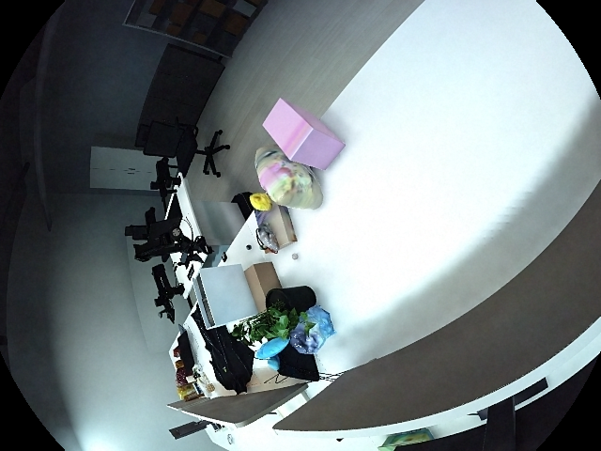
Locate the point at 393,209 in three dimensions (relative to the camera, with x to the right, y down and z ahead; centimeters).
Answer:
(23.7, -4.2, 53.4)

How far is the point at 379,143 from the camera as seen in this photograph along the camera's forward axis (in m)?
0.553

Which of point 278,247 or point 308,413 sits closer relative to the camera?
point 308,413

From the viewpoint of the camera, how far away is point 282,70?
6.243 feet

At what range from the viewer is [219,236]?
5.532 feet

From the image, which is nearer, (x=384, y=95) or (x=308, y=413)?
(x=308, y=413)

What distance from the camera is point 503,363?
5.61 inches

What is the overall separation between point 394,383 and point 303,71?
219.3 cm

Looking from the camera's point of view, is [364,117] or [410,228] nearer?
[410,228]

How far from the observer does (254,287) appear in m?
0.776

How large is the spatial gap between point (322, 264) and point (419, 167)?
0.399 metres

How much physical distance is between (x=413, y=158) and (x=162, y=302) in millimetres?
1771

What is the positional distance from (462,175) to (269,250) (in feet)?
2.113

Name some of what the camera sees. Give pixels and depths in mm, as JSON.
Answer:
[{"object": "pink box", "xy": [310, 132], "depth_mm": 513}, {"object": "potted plant", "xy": [278, 315], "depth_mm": 568}, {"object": "white rectangular container", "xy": [233, 304], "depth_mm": 715}]

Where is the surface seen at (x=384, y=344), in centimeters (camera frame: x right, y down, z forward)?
(23.6, 33.3, 53.9)

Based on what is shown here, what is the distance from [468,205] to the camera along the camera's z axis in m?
0.408

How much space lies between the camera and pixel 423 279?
47.9 centimetres

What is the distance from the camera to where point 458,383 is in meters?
0.178
